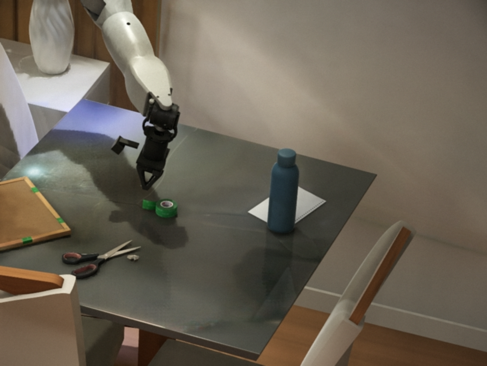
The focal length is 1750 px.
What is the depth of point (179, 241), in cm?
427.6
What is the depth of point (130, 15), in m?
4.408
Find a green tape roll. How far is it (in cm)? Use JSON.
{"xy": [167, 208], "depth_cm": 435.7}
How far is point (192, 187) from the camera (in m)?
4.496
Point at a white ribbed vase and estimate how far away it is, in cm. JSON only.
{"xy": [56, 35], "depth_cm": 500.4}
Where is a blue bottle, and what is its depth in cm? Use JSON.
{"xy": [283, 176], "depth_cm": 424.7}
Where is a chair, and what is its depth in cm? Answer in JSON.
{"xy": [344, 335], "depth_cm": 376.8}
